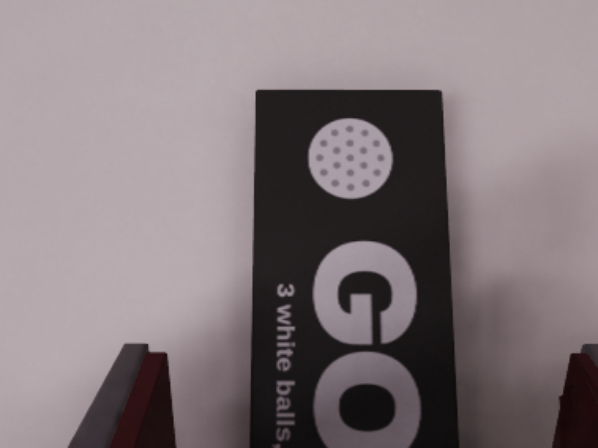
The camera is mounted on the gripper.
What distance is the black packet @ (346, 197) from the camera at (m)? Return JSON.
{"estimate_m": 0.136}
What distance is the surface at (272, 434) from the camera at (m)? Return JSON.
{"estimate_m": 0.126}
What distance is the surface at (177, 100) from the camera at (m)? Return JSON.
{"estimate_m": 0.178}
What distance is the surface at (111, 256) from the camera at (m)? Return JSON.
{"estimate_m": 0.169}
What distance is the surface at (370, 297) from the camera at (m)? Return JSON.
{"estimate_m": 0.132}
What distance is the surface at (467, 101) from the camera at (m)? Return JSON.
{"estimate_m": 0.180}
How far does the surface at (420, 101) lie from the point of view of this shot (m)? Return JSON.
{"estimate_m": 0.141}
